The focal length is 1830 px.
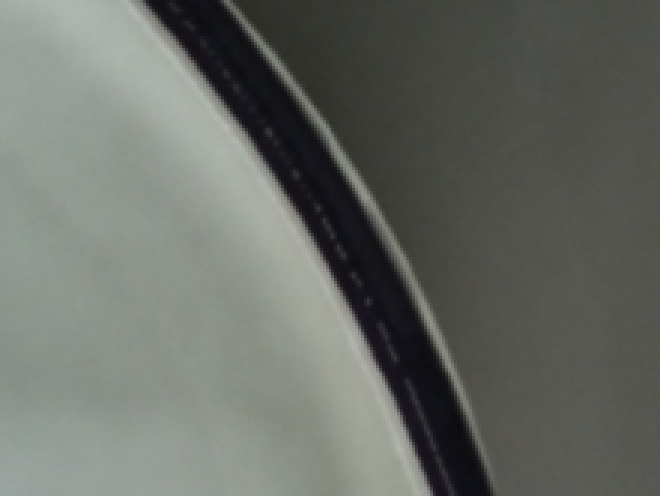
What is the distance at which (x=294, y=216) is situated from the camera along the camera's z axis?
3.45 inches

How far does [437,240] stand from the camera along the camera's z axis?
6.14 inches

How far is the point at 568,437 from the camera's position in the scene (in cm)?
15.6

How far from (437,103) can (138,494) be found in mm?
42

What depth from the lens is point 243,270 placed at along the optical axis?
14.4 centimetres

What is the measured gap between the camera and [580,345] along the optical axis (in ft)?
0.507

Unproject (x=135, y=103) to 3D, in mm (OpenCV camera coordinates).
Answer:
(-15, -11, 140)

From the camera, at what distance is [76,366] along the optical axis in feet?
0.510

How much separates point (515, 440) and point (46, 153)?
0.046 metres

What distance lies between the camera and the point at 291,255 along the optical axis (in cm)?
13.0

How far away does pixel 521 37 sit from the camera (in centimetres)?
15.3

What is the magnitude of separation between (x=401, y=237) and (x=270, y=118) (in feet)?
0.229

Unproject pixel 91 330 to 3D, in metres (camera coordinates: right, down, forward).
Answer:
(-0.020, 0.007, 0.154)

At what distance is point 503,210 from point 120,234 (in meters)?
0.032

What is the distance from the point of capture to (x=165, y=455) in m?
0.154

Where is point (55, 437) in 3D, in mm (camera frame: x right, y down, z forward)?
(-23, 16, 157)

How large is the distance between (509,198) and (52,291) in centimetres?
3.9
